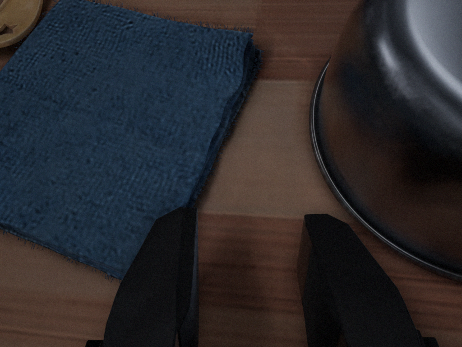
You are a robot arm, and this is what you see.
| depth reading for the blue cloth at <118, 154> | 6 in |
| forward gap from fingertips along the gripper's axis to the spot at <25, 152> | 2 in |
| the spot at <118, 157> L/R of the gripper | Left |
| the blue cloth at <118, 154> left or right of hand | Left |
